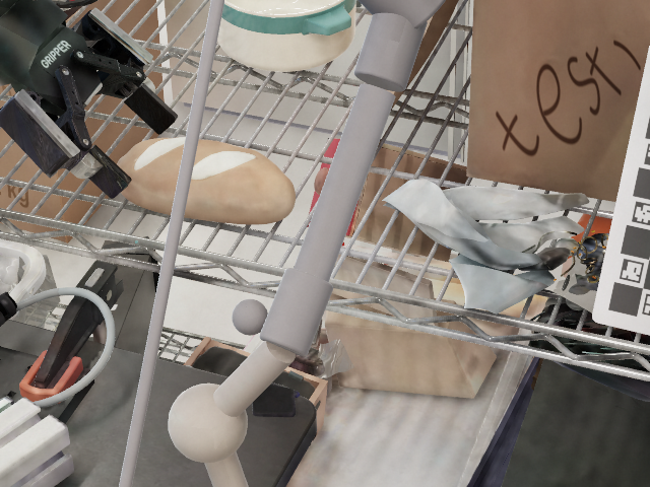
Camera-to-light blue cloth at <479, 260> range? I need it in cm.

Roughly 123.3 centimetres.

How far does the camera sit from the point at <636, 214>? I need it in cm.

Roughly 117.3 centimetres.

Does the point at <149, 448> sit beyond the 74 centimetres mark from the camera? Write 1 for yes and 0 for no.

1

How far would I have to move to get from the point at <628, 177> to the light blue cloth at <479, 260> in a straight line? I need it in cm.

Roughly 12.6 centimetres.

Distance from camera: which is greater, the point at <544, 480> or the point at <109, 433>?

The point at <544, 480>.

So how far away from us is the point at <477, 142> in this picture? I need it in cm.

Roughly 130.6 centimetres.

